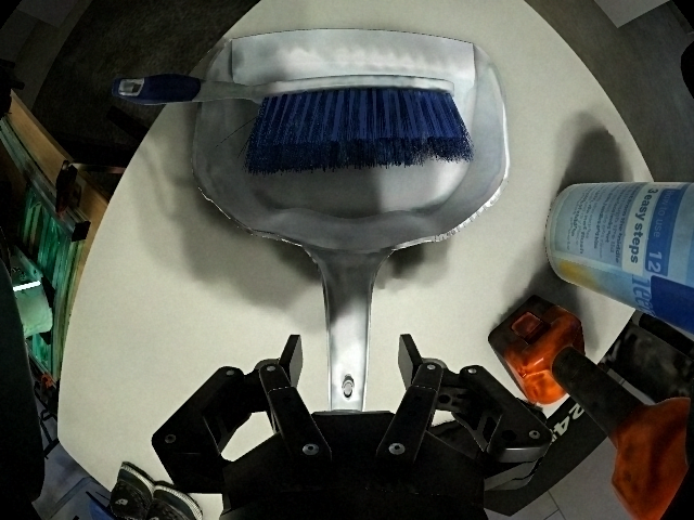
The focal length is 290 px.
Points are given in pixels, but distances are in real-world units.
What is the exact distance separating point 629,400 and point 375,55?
32.0cm

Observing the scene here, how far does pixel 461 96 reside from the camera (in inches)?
8.43

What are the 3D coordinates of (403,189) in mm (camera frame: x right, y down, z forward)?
(48, -60, 233)

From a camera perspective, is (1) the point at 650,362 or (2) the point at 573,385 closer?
(2) the point at 573,385

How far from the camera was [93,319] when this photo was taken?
0.878ft

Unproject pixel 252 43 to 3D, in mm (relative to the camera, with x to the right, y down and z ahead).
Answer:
(-86, -196, 198)

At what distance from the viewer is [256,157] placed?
19.0 centimetres

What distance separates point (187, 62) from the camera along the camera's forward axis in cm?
95.7

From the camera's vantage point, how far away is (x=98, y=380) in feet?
0.946

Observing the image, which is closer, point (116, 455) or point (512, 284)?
point (512, 284)

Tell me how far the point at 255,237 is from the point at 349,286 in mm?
102

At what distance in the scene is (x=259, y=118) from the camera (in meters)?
0.184

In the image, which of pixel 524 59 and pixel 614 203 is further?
pixel 524 59

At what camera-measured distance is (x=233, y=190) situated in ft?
0.691

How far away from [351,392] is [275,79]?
0.268m

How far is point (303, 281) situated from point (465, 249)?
0.149 meters

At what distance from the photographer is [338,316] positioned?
0.659 ft
